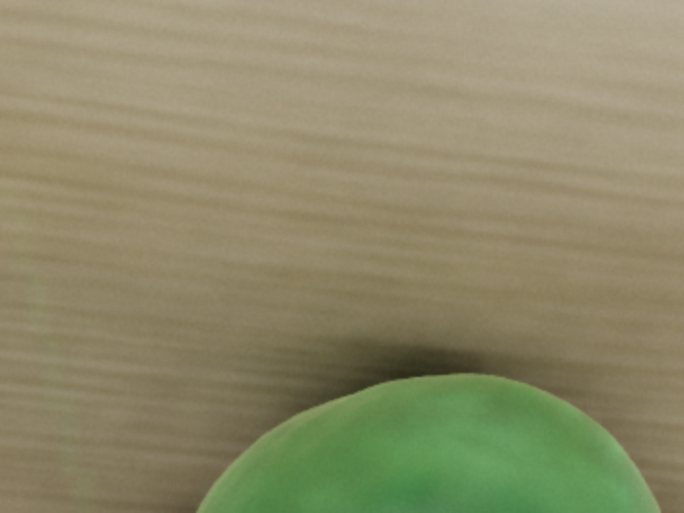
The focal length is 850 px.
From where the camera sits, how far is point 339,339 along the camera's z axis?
0.160 m

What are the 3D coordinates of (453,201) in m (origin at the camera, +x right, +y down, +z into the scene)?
(0.020, -0.010, 0.151)

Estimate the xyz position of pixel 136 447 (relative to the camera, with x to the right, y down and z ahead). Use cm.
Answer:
(-4.0, 3.8, 17.1)

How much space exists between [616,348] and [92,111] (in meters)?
0.102

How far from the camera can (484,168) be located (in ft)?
0.489

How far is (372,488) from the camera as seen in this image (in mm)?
103

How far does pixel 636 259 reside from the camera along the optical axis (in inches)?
5.90

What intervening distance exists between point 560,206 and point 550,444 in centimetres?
5.3

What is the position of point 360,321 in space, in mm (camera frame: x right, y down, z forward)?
(4, 12, 159)

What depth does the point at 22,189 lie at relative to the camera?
160 millimetres

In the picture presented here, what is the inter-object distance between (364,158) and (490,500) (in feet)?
0.230

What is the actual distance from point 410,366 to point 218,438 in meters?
0.041

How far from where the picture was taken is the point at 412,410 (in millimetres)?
115

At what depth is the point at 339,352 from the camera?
161 millimetres

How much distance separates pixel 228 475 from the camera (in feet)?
0.415

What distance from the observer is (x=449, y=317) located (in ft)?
0.514

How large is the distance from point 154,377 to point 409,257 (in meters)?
0.054
